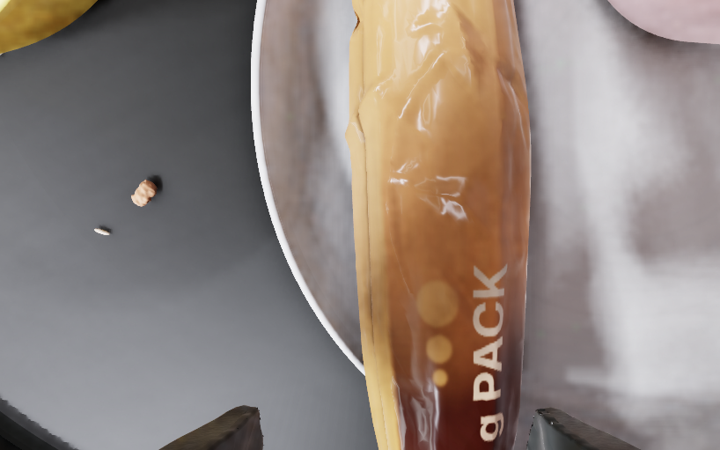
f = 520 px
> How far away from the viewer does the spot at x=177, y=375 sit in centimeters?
The spot at x=177, y=375 has a depth from the camera of 15.4cm.
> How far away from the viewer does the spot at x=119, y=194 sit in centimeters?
The spot at x=119, y=194 has a depth from the camera of 14.1cm.
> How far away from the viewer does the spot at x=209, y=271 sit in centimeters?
The spot at x=209, y=271 has a depth from the camera of 14.5cm.
